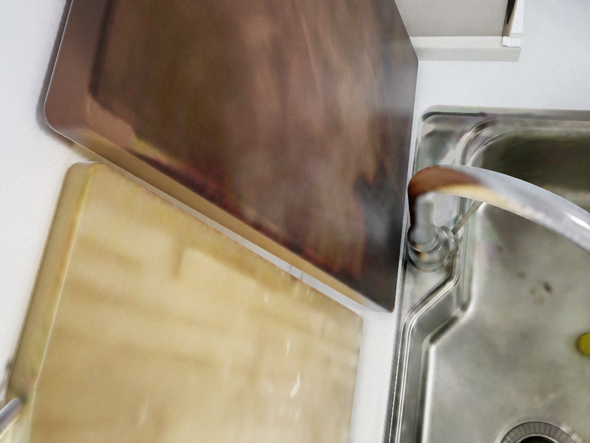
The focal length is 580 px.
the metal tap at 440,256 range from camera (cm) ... 65
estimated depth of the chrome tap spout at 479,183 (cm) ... 41
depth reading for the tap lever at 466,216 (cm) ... 65
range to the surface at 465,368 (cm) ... 82
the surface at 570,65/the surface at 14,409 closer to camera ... surface at 14,409
